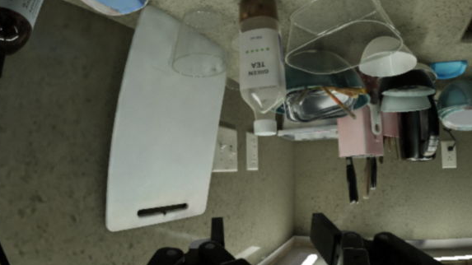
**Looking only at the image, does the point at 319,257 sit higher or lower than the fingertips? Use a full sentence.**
The point at 319,257 is lower in the image.

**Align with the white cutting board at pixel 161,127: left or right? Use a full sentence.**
For alignment with the white cutting board at pixel 161,127, the direction of travel is left.

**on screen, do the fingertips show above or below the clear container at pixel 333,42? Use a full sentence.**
The fingertips appear below the clear container at pixel 333,42 in the picture.

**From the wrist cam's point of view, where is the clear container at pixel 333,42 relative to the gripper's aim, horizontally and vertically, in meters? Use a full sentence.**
To line the gripper up with the clear container at pixel 333,42, it should move 0.184m to the right and 0.224m up.

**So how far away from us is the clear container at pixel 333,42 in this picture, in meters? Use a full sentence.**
The distance between the camera and the clear container at pixel 333,42 comes out to 0.409m.

